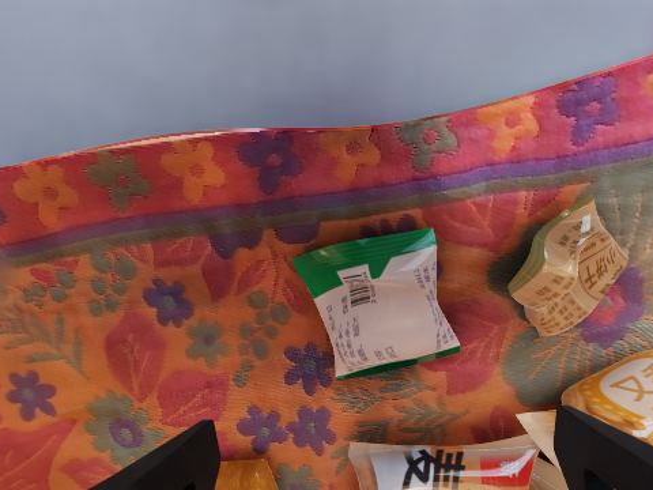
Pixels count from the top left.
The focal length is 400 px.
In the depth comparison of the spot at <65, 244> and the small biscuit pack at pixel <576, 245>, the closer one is the small biscuit pack at pixel <576, 245>.
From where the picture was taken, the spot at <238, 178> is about 8.1 inches away.
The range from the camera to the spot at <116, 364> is 9.6 inches.
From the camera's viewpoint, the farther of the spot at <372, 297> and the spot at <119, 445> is the spot at <119, 445>.
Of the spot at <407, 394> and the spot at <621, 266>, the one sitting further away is the spot at <407, 394>.
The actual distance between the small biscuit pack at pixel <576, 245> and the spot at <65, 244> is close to 10.0 inches.
